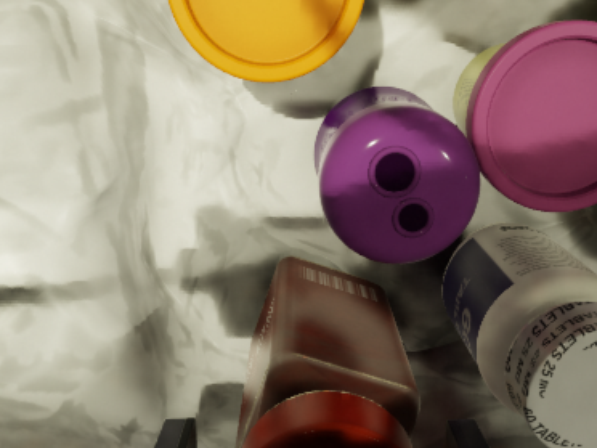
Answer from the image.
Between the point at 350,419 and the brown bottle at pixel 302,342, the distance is 34 mm.
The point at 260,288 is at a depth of 255 mm.
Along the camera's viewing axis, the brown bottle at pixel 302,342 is 181 mm out.
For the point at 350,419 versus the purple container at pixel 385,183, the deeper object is the purple container at pixel 385,183.
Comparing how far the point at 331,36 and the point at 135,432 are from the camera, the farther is the point at 135,432.
